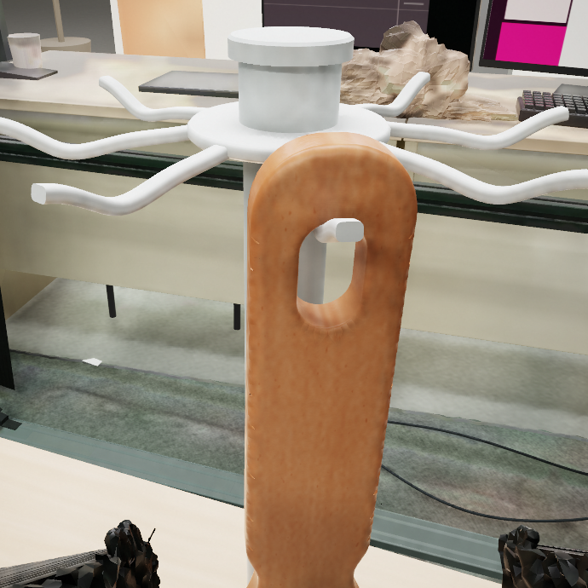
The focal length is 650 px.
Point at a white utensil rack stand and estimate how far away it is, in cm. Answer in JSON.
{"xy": [310, 70], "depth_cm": 11.9}
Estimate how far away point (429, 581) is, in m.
0.52
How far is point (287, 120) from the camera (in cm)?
12.3
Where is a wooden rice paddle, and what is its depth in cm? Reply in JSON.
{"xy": [310, 555], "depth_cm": 13.5}
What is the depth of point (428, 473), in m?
1.46
